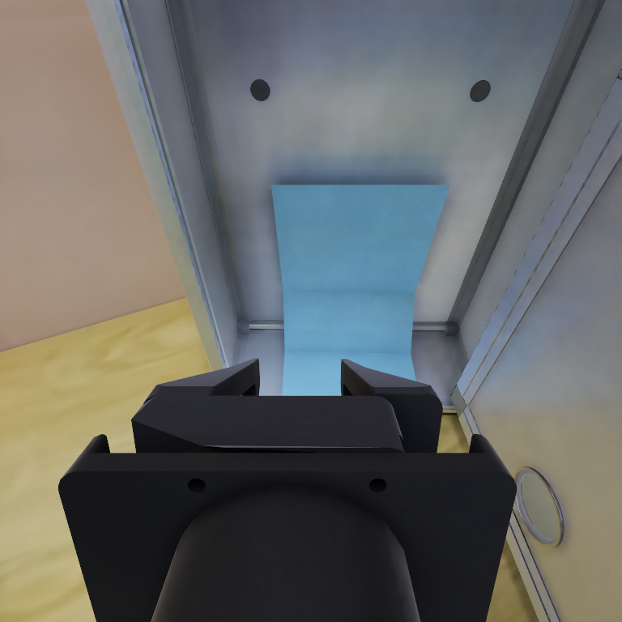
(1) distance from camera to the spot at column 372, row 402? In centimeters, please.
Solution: 11.0 cm
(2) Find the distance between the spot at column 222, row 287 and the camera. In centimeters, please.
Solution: 28.8 cm
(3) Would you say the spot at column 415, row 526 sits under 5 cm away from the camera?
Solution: no
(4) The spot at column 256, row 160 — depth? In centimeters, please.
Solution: 23.8 cm
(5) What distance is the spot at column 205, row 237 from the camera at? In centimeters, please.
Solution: 24.2 cm
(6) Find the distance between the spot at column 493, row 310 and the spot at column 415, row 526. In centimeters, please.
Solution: 21.6 cm
